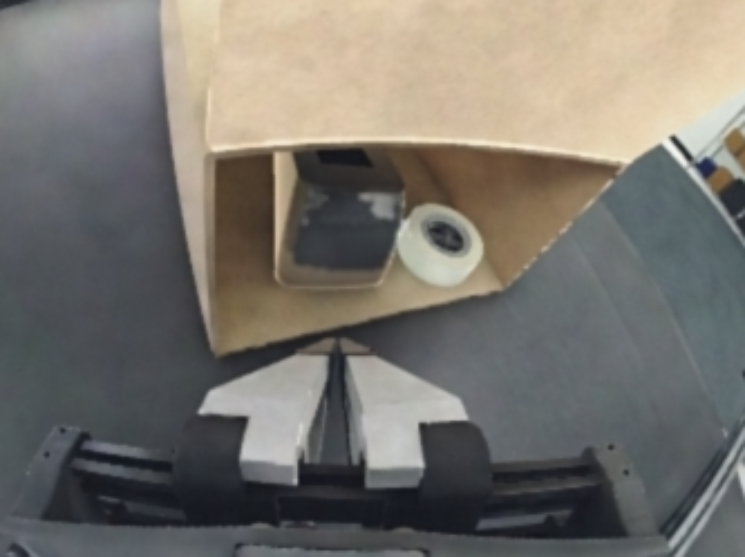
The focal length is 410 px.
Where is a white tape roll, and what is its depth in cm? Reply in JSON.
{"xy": [439, 231], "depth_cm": 24.6}
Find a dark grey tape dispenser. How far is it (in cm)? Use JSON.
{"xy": [325, 211], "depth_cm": 17.5}
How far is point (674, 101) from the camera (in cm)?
9.9
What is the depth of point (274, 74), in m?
0.07
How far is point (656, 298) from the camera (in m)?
0.32
